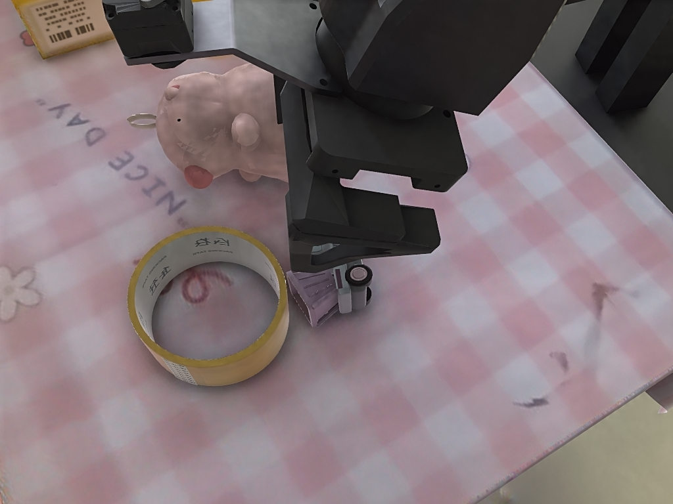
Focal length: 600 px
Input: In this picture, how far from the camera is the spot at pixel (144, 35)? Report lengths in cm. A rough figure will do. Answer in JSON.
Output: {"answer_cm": 21}
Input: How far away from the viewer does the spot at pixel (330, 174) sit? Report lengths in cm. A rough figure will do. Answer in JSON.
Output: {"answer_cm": 23}
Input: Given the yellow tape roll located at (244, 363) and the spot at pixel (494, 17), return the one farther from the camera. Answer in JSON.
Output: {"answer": "yellow tape roll located at (244, 363)"}
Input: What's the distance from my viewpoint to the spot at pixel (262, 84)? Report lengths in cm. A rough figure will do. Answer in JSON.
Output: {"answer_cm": 35}
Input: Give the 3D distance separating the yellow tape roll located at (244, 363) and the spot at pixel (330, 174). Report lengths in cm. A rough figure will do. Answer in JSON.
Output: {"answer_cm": 14}
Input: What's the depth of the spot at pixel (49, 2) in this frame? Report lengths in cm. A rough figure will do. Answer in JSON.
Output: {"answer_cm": 41}
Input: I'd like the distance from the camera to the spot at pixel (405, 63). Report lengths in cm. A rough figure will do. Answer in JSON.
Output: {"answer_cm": 20}
